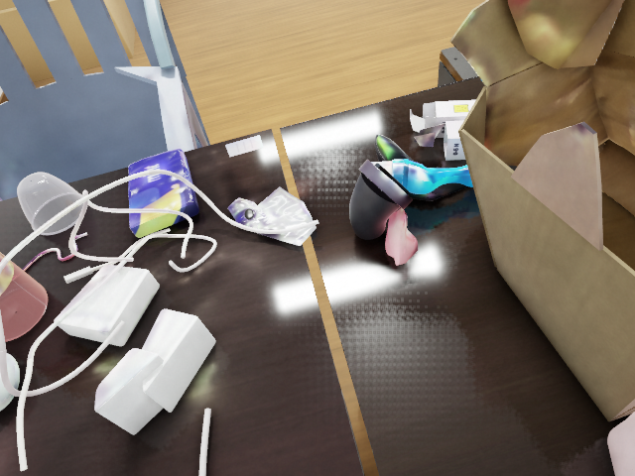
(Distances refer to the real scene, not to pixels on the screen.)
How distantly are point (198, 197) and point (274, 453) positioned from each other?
0.30m

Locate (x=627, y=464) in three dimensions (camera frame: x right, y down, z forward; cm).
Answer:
(18.7, 13.7, 26.4)

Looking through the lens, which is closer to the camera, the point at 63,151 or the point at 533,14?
the point at 533,14

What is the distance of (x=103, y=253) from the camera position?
489 mm

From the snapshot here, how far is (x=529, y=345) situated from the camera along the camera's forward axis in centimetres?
35.5

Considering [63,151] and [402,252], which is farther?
[63,151]

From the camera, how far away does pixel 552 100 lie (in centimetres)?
36.9

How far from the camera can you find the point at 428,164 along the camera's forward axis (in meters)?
0.50

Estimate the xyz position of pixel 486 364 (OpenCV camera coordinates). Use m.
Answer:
(0.134, 0.101, 0.351)

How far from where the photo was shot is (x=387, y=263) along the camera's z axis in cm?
42.6

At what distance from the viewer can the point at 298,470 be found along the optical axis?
324mm

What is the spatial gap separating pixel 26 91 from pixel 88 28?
18.0 cm

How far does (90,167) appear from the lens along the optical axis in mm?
984

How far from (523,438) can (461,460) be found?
0.05 m

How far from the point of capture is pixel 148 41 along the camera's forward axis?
2.765 feet

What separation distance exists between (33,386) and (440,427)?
0.35 metres

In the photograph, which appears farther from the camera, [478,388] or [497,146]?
[497,146]
